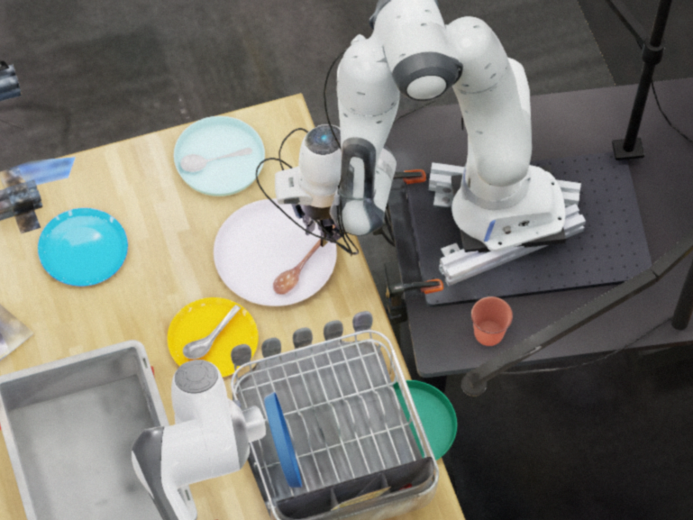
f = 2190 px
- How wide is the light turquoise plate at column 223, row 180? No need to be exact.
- 0.2 metres
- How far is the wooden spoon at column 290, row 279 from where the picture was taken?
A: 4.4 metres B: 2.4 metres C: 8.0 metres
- A
